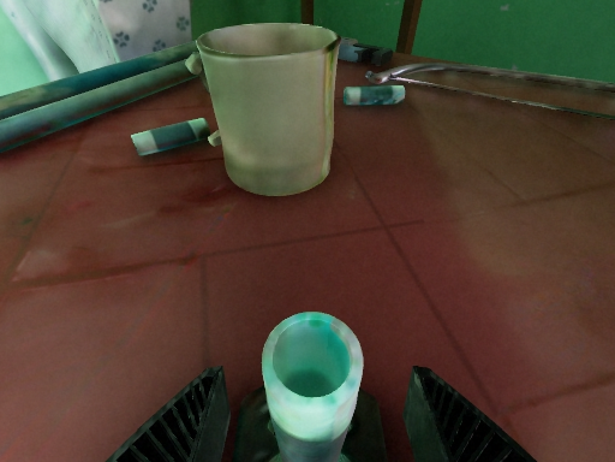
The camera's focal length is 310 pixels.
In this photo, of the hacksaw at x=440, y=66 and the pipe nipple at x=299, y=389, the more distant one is the hacksaw.
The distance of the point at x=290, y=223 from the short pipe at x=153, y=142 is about 16.2 centimeters.
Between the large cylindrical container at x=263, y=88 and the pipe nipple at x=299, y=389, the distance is 17.1 centimeters.
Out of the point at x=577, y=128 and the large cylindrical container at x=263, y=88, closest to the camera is the large cylindrical container at x=263, y=88.
